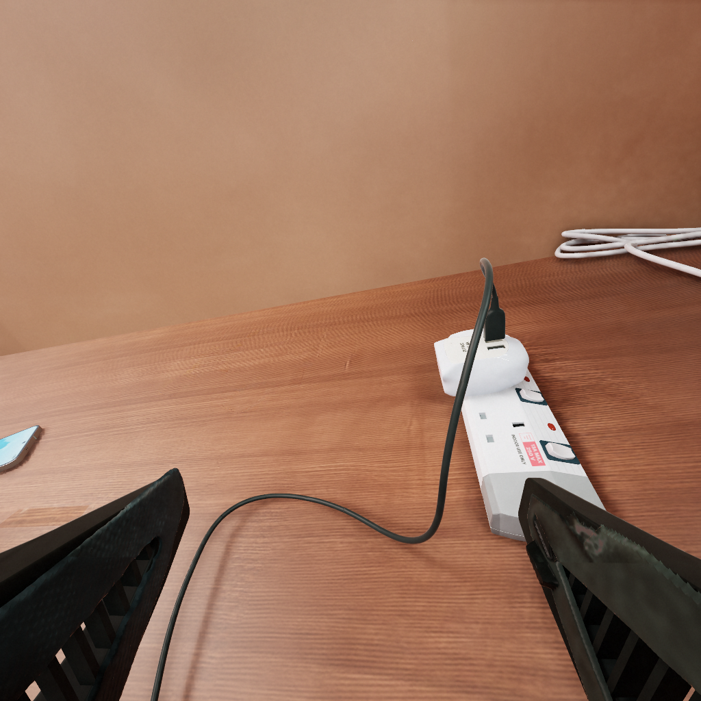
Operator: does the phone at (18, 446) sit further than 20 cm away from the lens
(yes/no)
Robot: Yes.
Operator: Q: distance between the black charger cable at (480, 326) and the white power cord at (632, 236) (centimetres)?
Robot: About 53.6 cm.
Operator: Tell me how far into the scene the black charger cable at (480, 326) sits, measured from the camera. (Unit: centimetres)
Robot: About 14.0 cm.
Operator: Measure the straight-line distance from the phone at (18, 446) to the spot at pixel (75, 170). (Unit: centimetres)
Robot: About 40.4 cm.
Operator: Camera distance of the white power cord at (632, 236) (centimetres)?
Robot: About 49.4 cm.
